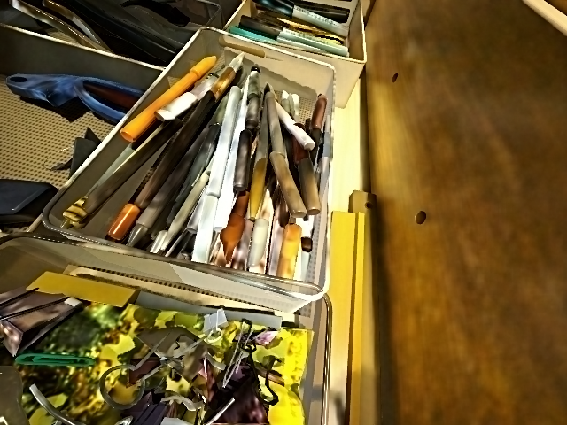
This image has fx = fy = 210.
### what is distance of the marker near (291, 10) to the camera
28.0 cm

### How far away from the viewer does point (308, 42) sit?
25.0 cm

### Range to point (473, 380)?
7.7 cm

### Let me know the depth of point (335, 200).
19.0 cm

### I need to know which of point (397, 200) and point (471, 297) is farther from the camera.
Point (397, 200)

### Let me check the distance from point (541, 320) to the marker near (291, 10).
37.3 cm

### Distance of point (541, 320) from the lens?
6.3 cm

